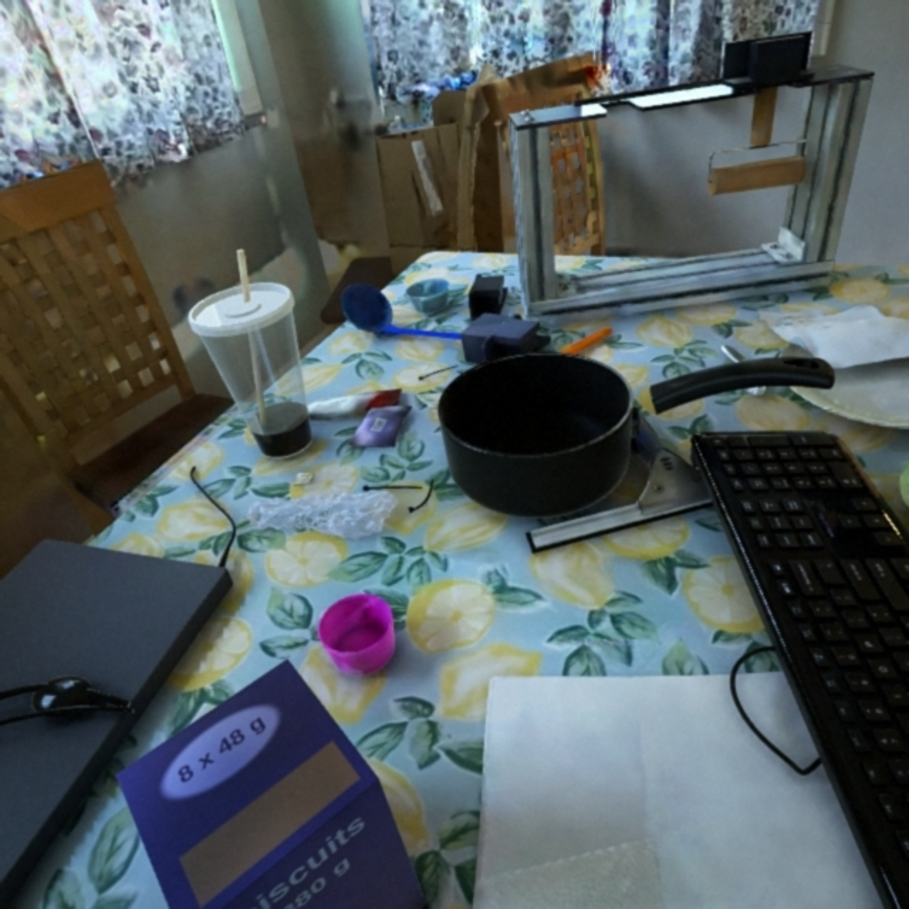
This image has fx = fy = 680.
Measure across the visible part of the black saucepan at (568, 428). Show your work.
Physical size ≈ 19.5 cm
Endpoints: (446, 453), (640, 414)
Apparent size = √((640 − 446)² + (453 − 414)²) = 198 px
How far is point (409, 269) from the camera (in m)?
1.210
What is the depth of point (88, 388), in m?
1.401
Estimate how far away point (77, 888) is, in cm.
42.3
